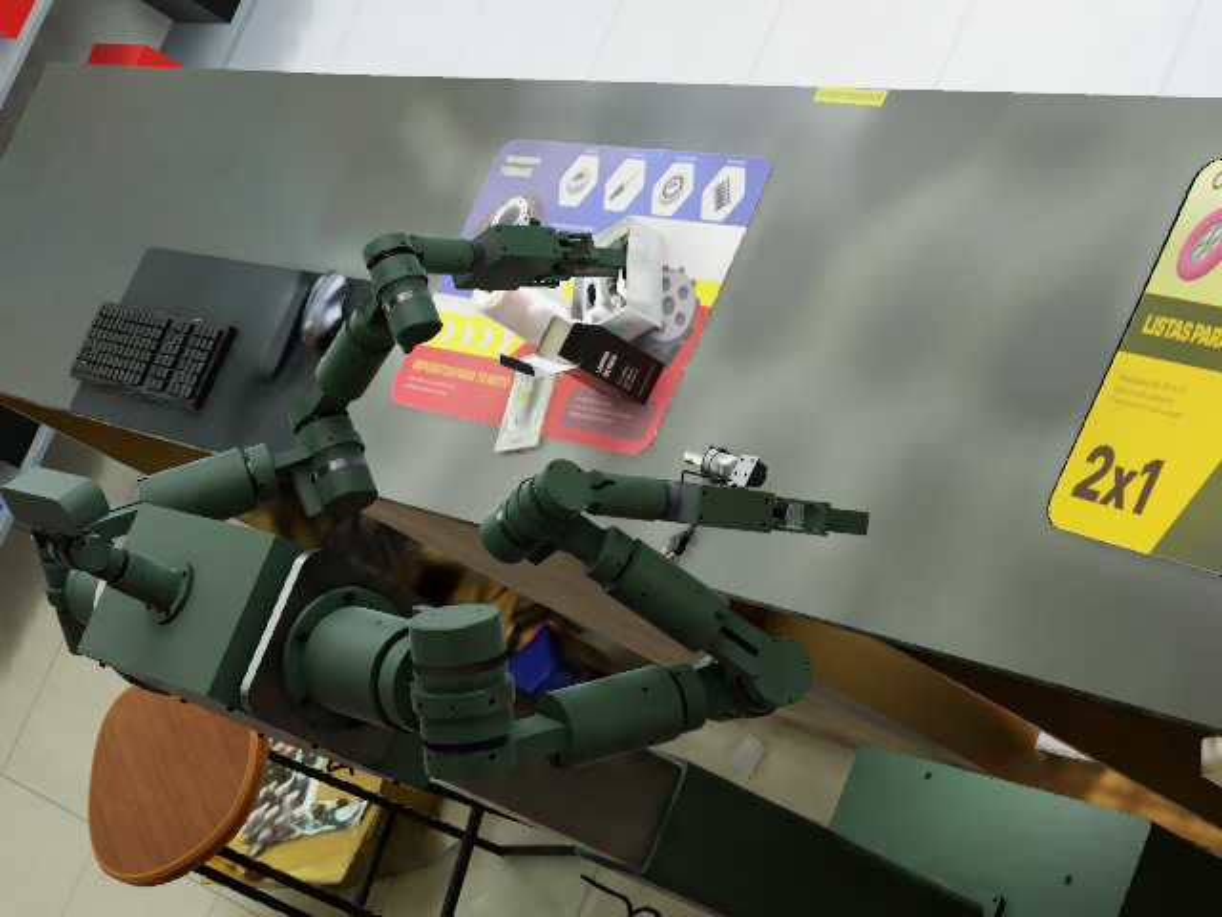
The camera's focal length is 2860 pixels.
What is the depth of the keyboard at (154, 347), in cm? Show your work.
Physical size ≈ 13.3 cm
Edge pixels: (143, 395), (163, 313)
Size in the image = √((163 − 143)² + (395 − 313)²) = 84 px
Distance = focal length × physical size / size in the image = 2860 × 13.3 / 84 = 452.8 cm
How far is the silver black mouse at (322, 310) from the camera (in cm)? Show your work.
Physical size ≈ 11.5 cm
Edge pixels: (311, 345), (336, 271)
Size in the image = √((336 − 311)² + (345 − 271)²) = 78 px
Distance = focal length × physical size / size in the image = 2860 × 11.5 / 78 = 421.7 cm
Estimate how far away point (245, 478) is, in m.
3.32
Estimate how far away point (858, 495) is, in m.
3.02
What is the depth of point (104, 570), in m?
2.88
